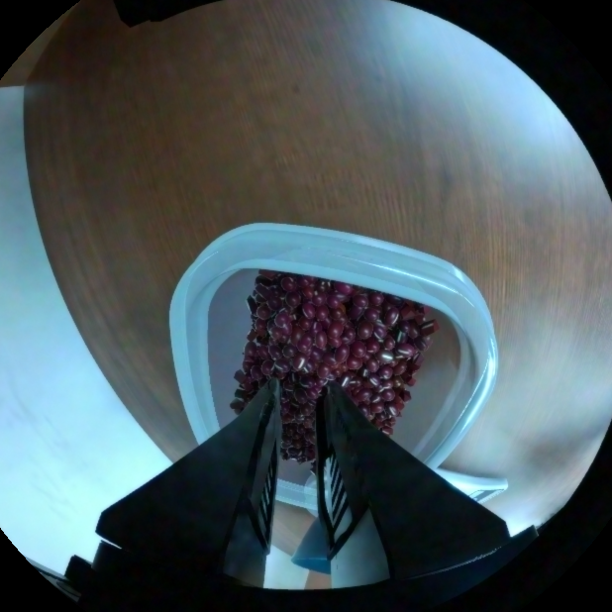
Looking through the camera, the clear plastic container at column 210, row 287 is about 8.3 cm away.
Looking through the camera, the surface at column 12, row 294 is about 16.3 cm away.
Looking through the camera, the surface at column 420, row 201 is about 11.4 cm away.
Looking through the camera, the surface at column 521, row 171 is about 9.0 cm away.
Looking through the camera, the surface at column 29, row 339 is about 18.1 cm away.
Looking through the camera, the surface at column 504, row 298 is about 12.1 cm away.
